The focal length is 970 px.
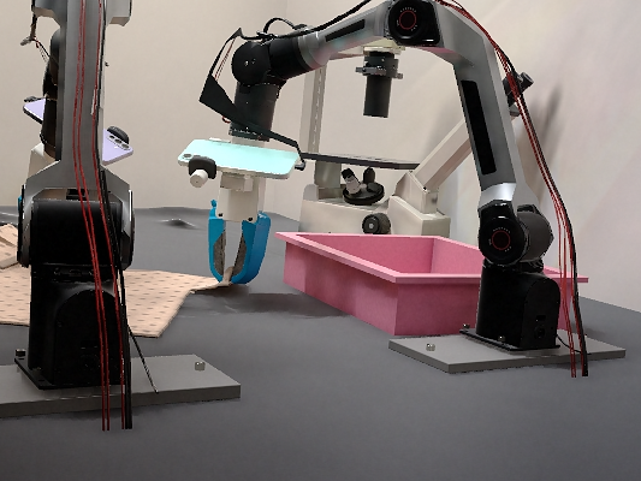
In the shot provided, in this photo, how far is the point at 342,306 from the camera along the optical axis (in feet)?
4.375

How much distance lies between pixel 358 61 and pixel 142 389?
143.2 cm

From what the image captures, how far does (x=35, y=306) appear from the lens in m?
0.843

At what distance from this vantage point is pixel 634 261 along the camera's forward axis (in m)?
1.524

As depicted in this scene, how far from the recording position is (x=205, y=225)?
2150mm

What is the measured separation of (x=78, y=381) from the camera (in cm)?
82.5

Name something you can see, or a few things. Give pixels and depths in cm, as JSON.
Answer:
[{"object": "tub", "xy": [441, 268], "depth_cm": 159.3}]

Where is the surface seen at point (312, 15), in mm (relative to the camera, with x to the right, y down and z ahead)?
(-20, -539, 2329)

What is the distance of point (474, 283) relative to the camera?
4.030 feet

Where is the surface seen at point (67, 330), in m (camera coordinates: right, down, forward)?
(-0.210, 0.075, 0.813)

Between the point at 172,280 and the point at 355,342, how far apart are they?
0.380m

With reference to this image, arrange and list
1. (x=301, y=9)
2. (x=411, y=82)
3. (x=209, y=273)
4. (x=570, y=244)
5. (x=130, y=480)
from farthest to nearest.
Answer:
1. (x=301, y=9)
2. (x=411, y=82)
3. (x=209, y=273)
4. (x=570, y=244)
5. (x=130, y=480)

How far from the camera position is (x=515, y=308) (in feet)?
3.648

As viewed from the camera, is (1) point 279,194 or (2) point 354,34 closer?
(2) point 354,34

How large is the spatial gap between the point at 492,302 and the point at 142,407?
465 millimetres

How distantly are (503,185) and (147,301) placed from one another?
18.89 inches

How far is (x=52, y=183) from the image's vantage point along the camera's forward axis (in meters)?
0.847

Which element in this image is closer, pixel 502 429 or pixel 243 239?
pixel 502 429
